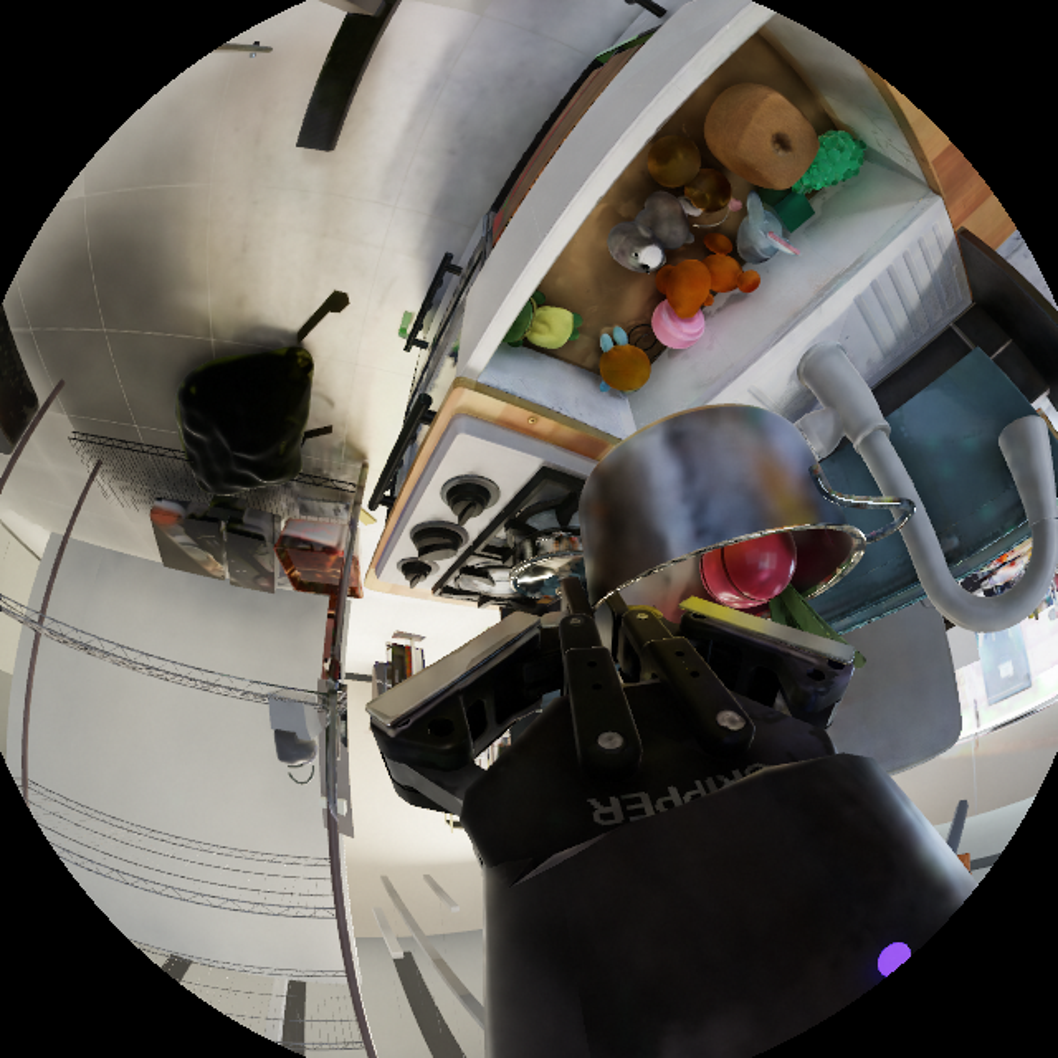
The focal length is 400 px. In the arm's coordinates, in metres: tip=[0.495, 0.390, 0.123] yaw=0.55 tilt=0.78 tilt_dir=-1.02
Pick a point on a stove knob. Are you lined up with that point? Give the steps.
Stove knob: pixel (430, 541)
Going straight down, the gripper lands at: (546, 330)
Offset right in the picture ~ -0.109 m
Offset up in the picture ~ -0.161 m
Picture right, in the arm's axes = (cos(yaw), sin(yaw)) = (cos(0.55), sin(0.55)) = (0.853, 0.523)
Picture up, in the arm's axes = (-sin(yaw), cos(yaw)) = (-0.523, 0.853)
Move = offset right * picture right + offset up * picture up = -0.109 * (0.853, 0.523) + (-0.161) * (-0.523, 0.853) = (-0.009, -0.194) m
Target = tip + move = (0.495, 0.390) + (-0.009, -0.194) = (0.486, 0.196) m
Distance to move = sqrt((-0.009)**2 + (-0.194)**2) = 0.194 m
Lined up (within 0.02 m)? 0.194 >= 0.02, so no
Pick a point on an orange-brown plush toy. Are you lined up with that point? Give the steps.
Orange-brown plush toy: pixel (633, 372)
Going straight down, the gripper lands at: (546, 330)
Offset right in the picture ~ 0.074 m
Offset up in the picture ~ -0.037 m
Picture right, in the arm's axes = (cos(yaw), sin(yaw)) = (cos(0.55), sin(0.55)) = (0.853, 0.523)
Picture up, in the arm's axes = (-sin(yaw), cos(yaw)) = (-0.523, 0.853)
Move = offset right * picture right + offset up * picture up = 0.074 * (0.853, 0.523) + (-0.037) * (-0.523, 0.853) = (0.082, 0.007) m
Target = tip + move = (0.495, 0.390) + (0.082, 0.007) = (0.577, 0.397) m
Distance to move = sqrt(0.082**2 + 0.007**2) = 0.082 m
Lined up (within 0.02 m)? 0.082 >= 0.02, so no
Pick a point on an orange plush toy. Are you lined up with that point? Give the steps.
Orange plush toy: pixel (690, 291)
Going straight down, the gripper lands at: (546, 330)
Offset right in the picture ~ 0.100 m
Offset up in the picture ~ 0.047 m
Picture right, in the arm's axes = (cos(yaw), sin(yaw)) = (cos(0.55), sin(0.55)) = (0.853, 0.523)
Picture up, in the arm's axes = (-sin(yaw), cos(yaw)) = (-0.523, 0.853)
Move = offset right * picture right + offset up * picture up = 0.100 * (0.853, 0.523) + 0.047 * (-0.523, 0.853) = (0.061, 0.092) m
Target = tip + move = (0.495, 0.390) + (0.061, 0.092) = (0.556, 0.482) m
Distance to move = sqrt(0.061**2 + 0.092**2) = 0.110 m
Lined up (within 0.02 m)? 0.110 >= 0.02, so no
